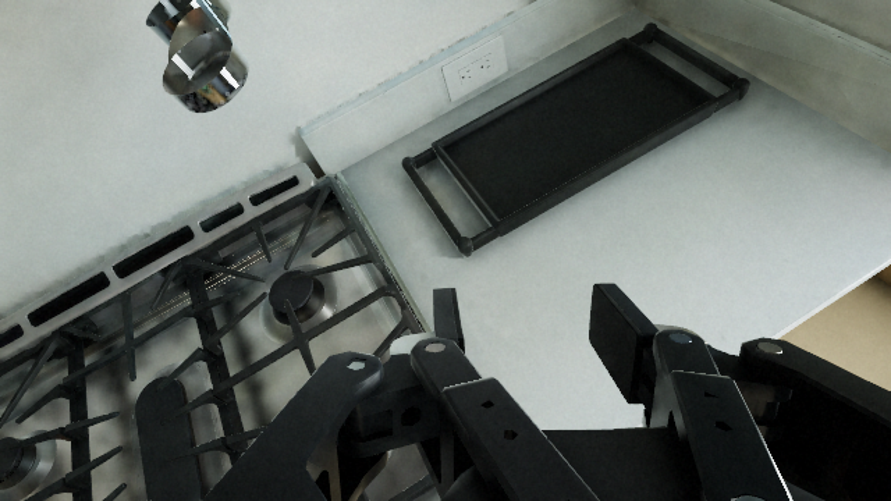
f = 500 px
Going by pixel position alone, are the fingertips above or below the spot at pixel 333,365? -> In the frame, the fingertips are above the spot at pixel 333,365.
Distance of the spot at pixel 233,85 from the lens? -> Close to 39.3 cm.
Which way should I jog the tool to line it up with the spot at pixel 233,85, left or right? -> Going by the photo, left.
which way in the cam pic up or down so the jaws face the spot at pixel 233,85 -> It has to go up to point at the spot at pixel 233,85.
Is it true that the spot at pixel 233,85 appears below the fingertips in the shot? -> No.
